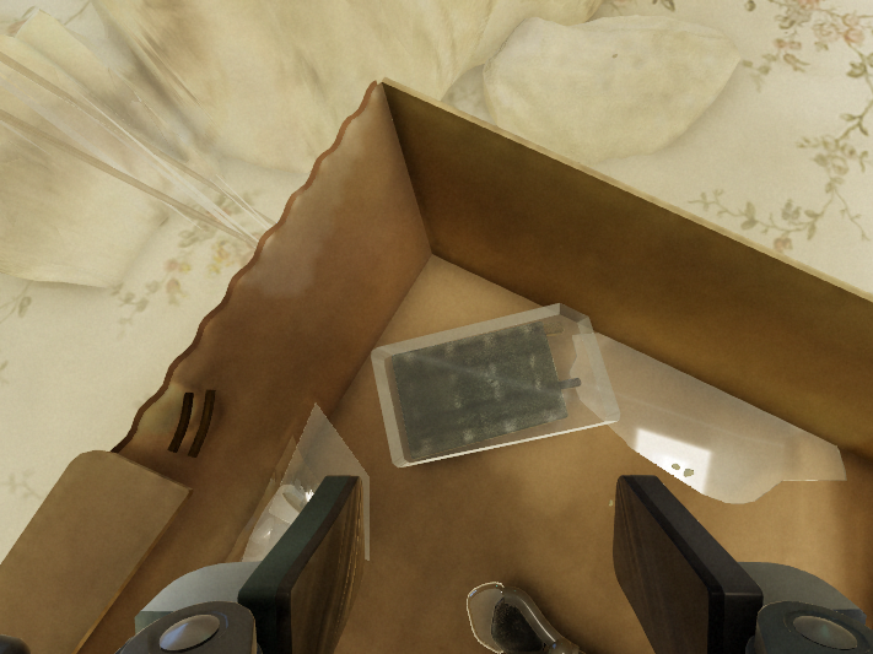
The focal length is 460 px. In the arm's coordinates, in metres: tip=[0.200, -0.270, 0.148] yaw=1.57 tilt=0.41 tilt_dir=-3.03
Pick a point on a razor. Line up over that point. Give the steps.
Razor: pixel (507, 617)
Spot straight below the gripper: (490, 492)
Error right in the image ≈ 0.006 m
Error up in the image ≈ -0.045 m
Image right, in the arm's axes = (cos(yaw), sin(yaw)) = (cos(1.57), sin(1.57)) = (0.001, 1.000)
Image up, in the arm's axes = (-sin(yaw), cos(yaw)) = (-1.000, 0.001)
Move = error right * image right + error up * image up = 0.006 * (0.001, 1.000) + (-0.045) * (-1.000, 0.001) = (0.045, 0.006) m
Target = tip + move = (0.200, -0.270) + (0.045, 0.006) = (0.245, -0.264) m
Length of the move = sqrt(0.045^2 + 0.006^2) = 0.045 m
Lined up before moving (within 0.02 m)? 0.045 >= 0.02, so no
